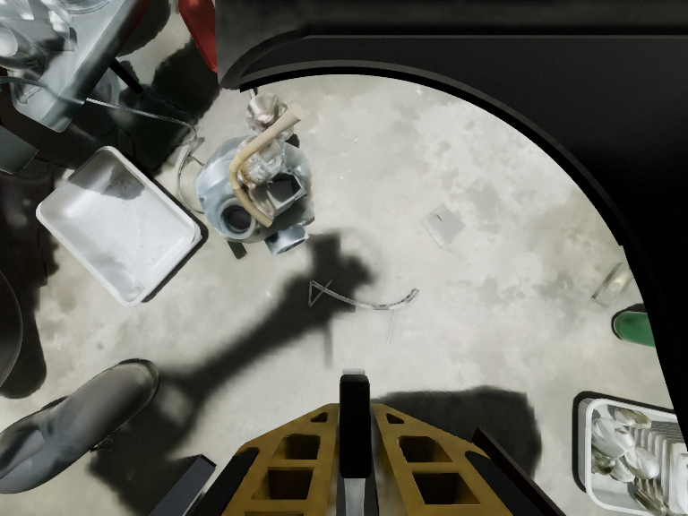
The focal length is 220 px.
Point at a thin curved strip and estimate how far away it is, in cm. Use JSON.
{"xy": [414, 292], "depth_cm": 46.7}
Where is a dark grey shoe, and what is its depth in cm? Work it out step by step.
Position in the image: (22, 442)
Endpoints: (61, 400), (89, 449)
Size in pixels = sqrt((89 - 61)^2 + (449 - 400)^2) = 56 px
True size: about 10.5 cm
Distance = focal length * true size / size in pixels = 220 * 10.5 / 56 = 41.2 cm
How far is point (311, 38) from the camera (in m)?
0.014
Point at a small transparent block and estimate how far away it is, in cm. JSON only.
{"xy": [611, 289], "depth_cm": 46.7}
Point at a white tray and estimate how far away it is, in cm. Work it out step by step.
Position in the image: (141, 251)
Endpoints: (80, 262), (157, 187)
Size in pixels = sqrt((157 - 80)^2 + (262 - 187)^2) = 107 px
True size: about 22.1 cm
Distance = focal length * true size / size in pixels = 220 * 22.1 / 107 = 45.4 cm
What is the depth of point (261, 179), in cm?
33.3
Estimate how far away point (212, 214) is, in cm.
34.4
